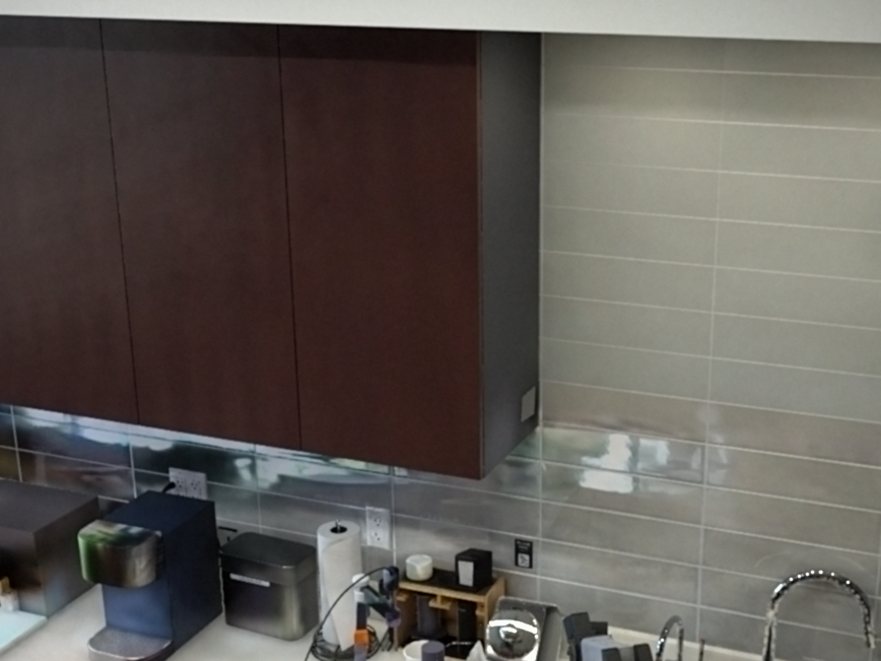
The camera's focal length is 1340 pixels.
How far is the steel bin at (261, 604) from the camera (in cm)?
347.6
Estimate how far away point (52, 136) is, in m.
3.010
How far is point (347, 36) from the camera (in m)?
2.664
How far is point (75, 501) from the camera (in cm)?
361.4
